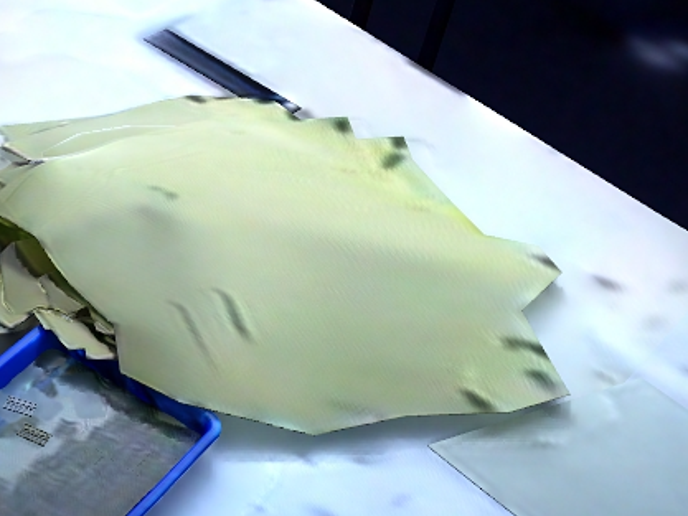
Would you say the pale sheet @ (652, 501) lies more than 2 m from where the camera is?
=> no
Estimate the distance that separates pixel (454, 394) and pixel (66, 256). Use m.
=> 0.4
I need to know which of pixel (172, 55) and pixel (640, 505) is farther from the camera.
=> pixel (172, 55)
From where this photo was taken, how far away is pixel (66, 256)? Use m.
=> 1.3
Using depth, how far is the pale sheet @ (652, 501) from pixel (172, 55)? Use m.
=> 0.9
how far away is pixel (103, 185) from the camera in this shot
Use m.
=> 1.4
